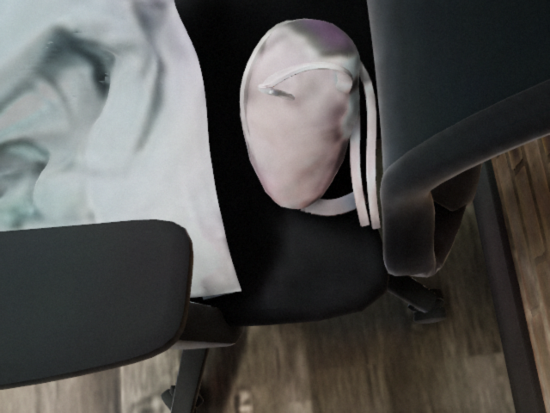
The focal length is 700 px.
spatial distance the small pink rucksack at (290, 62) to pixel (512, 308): 62.0 cm
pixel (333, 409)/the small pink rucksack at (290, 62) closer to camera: the small pink rucksack at (290, 62)
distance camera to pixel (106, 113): 59.1 cm
